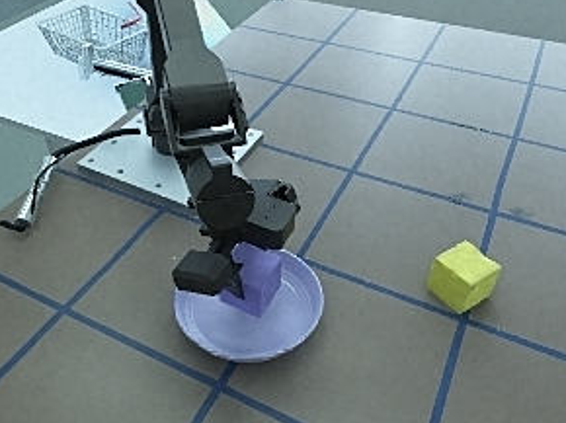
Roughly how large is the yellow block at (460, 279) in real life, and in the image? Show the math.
True size ≈ 8.1 cm
Endpoints: (443, 301), (481, 253)
Apparent size = √((481 − 443)² + (301 − 253)²) = 61 px
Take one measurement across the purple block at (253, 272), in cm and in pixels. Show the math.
True size ≈ 8.0 cm
Endpoints: (239, 309), (263, 251)
Apparent size = √((263 − 239)² + (309 − 251)²) = 63 px
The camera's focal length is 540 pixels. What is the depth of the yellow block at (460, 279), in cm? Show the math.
Distance from the camera = focal length × true size ÷ apparent size = 540 × 8.1 ÷ 61 = 71.7 cm
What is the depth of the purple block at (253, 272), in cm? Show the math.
Distance from the camera = focal length × true size ÷ apparent size = 540 × 8.0 ÷ 63 = 68.6 cm
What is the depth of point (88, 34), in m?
1.59
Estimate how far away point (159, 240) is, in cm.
83.5
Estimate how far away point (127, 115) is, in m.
1.11
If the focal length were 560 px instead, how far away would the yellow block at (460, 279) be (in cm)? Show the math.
Distance from the camera = focal length × true size ÷ apparent size = 560 × 8.1 ÷ 61 = 74.4 cm
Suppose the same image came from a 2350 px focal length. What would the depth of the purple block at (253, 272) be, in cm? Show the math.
Distance from the camera = focal length × true size ÷ apparent size = 2350 × 8.0 ÷ 63 = 298.4 cm
